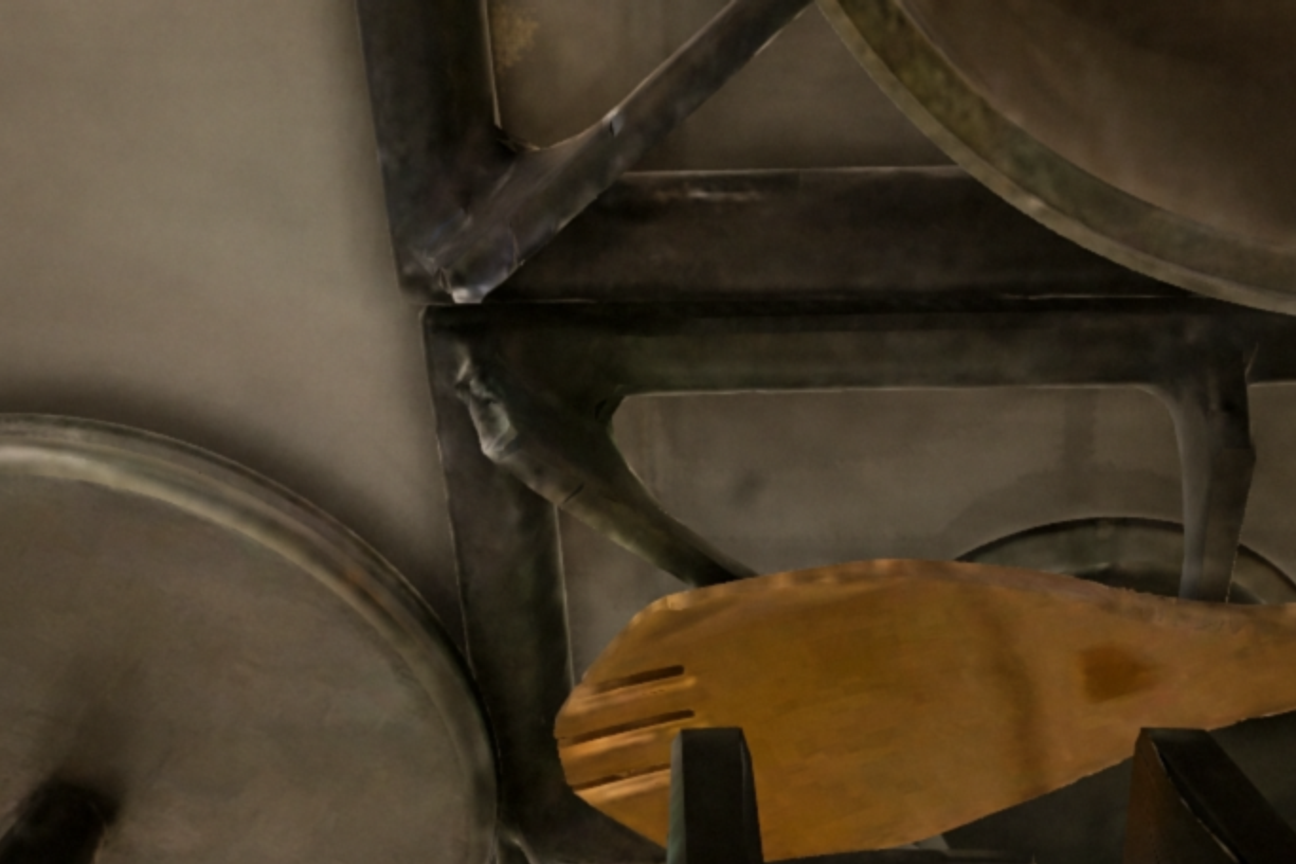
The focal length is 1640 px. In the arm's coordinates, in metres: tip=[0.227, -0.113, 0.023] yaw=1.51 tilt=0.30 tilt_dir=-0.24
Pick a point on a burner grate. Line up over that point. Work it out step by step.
Burner grate: pixel (495, 247)
Where the gripper would land: (867, 321)
Offset right in the picture: about -0.058 m
Offset up in the picture: about 0.019 m
Picture right, in the arm's axes = (cos(yaw), sin(yaw)) = (cos(1.51), sin(1.51)) = (0.061, 0.998)
Picture up, in the arm's axes = (-sin(yaw), cos(yaw)) = (-0.998, 0.061)
Move = offset right * picture right + offset up * picture up = -0.058 * (0.061, 0.998) + 0.019 * (-0.998, 0.061) = (-0.022, -0.057) m
Goal = tip + move = (0.227, -0.113) + (-0.022, -0.057) = (0.205, -0.170) m
Distance to move = sqrt((-0.022)^2 + (-0.057)^2) = 0.061 m
Lined up already (within 0.02 m)? 0.061 >= 0.02, so no
